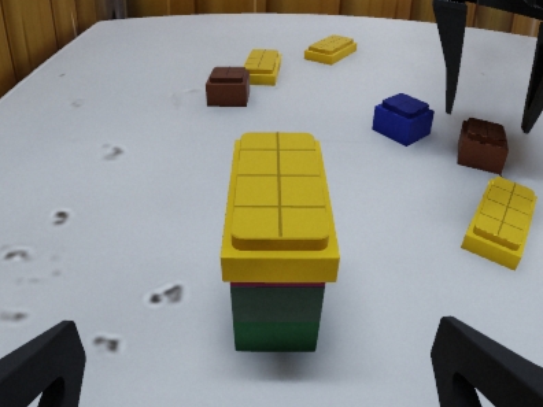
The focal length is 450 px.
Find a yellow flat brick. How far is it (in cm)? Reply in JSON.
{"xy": [288, 235], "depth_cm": 11.7}
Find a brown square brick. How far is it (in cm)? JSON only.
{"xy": [480, 154], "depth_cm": 26.8}
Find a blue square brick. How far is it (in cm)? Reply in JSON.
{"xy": [402, 118], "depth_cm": 29.0}
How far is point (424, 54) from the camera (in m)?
0.469
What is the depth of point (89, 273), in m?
0.205
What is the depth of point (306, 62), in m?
0.434
